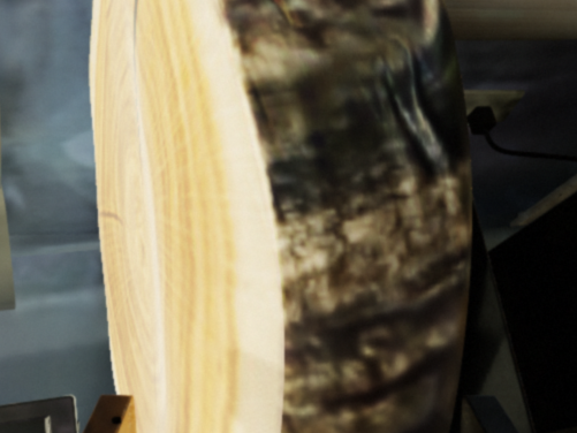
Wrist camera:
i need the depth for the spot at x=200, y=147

20.5 cm.

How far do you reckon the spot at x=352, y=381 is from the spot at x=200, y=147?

7.7 cm.

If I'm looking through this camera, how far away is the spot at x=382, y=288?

19.8 cm.

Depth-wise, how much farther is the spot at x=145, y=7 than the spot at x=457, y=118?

4.9 cm.

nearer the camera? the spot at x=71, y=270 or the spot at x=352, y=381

The spot at x=352, y=381.

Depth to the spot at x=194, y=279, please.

21.5 cm.

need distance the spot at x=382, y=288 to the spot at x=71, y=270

85.1 cm.

